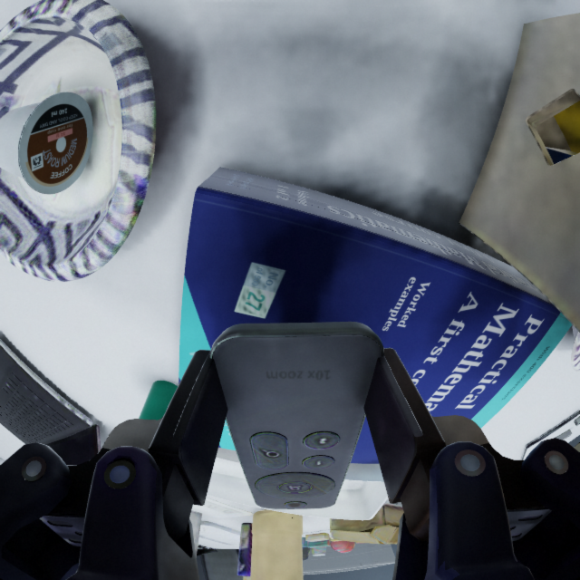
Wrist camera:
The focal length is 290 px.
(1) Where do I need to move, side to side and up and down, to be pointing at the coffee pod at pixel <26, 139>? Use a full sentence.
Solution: The sideways and vertical offset from the gripper's axis to the coffee pod at pixel <26, 139> is 11.2 centimeters left and 8.5 centimeters up.
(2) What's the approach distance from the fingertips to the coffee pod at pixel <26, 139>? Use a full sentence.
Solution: Depth-wise, along the approach, the coffee pod at pixel <26, 139> lies in front of the fingers by 2.3 centimeters.
